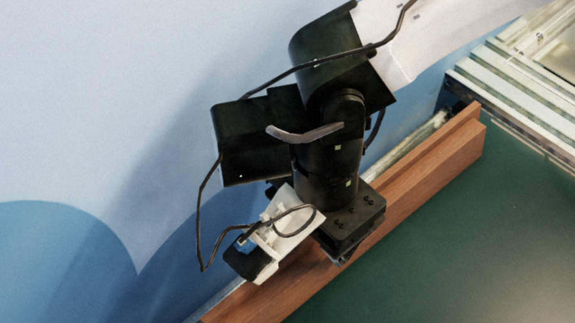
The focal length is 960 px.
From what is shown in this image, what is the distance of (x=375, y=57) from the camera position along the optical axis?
728mm

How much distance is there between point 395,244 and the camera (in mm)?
1025

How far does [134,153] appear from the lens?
2.693ft

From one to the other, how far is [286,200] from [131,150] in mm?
152

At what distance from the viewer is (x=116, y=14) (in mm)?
707

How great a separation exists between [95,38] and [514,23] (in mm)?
682

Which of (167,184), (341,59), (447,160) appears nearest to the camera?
(341,59)

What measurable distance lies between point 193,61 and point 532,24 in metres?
0.597

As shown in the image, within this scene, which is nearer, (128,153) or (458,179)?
(128,153)

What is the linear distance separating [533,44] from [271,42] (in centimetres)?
46.6

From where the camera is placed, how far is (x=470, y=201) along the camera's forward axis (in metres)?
1.057

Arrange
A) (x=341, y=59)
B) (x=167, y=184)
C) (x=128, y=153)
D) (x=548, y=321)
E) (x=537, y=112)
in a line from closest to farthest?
(x=341, y=59) < (x=128, y=153) < (x=167, y=184) < (x=548, y=321) < (x=537, y=112)

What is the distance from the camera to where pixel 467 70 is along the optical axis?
3.886 feet

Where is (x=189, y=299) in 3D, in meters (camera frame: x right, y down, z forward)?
(-0.105, 0.148, 1.032)

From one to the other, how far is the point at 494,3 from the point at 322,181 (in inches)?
8.54

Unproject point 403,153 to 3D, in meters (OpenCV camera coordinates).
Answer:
(0.142, -0.009, 1.179)

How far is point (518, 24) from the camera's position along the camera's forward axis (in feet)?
4.029

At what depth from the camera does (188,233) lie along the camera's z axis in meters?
0.960

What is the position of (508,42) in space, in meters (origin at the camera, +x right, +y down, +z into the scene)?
(0.280, -0.152, 1.222)

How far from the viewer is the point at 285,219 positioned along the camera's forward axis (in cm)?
86.4

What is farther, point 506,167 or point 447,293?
point 506,167

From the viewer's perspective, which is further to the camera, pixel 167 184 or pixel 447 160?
pixel 447 160

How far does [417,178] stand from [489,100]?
19.4 cm
